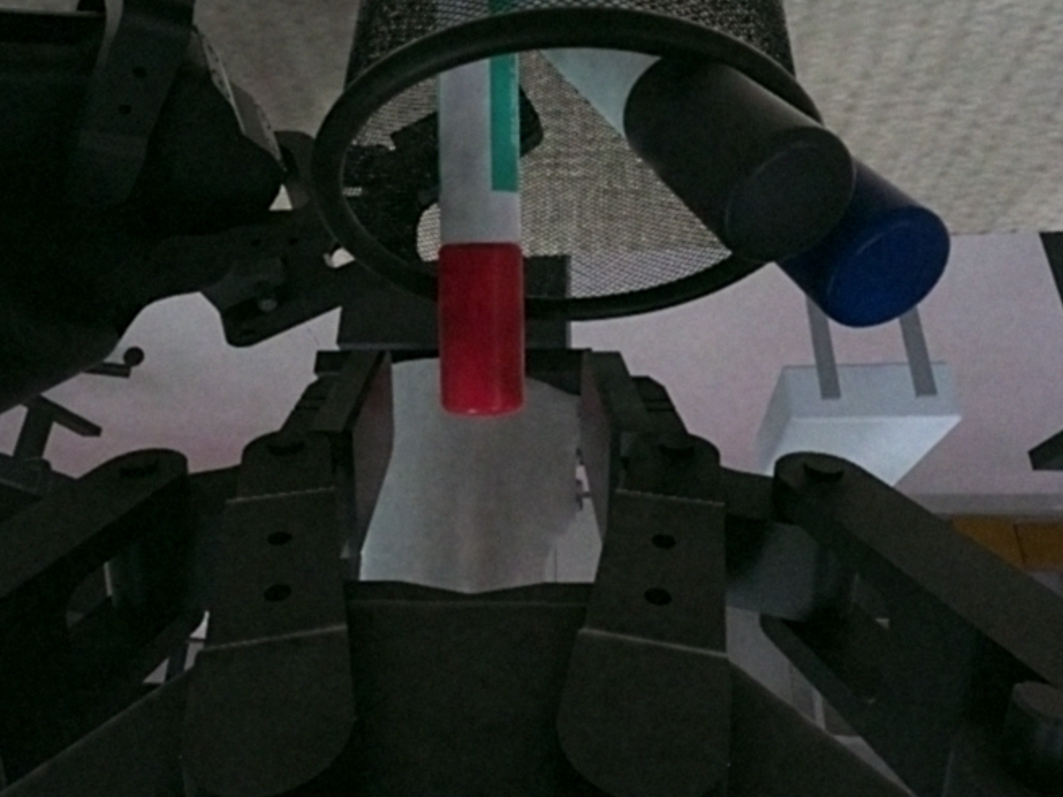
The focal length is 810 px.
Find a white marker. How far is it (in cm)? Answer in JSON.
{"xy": [494, 185], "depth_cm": 16.0}
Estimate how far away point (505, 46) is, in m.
0.107
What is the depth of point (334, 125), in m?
0.123
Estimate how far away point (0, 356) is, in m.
0.159
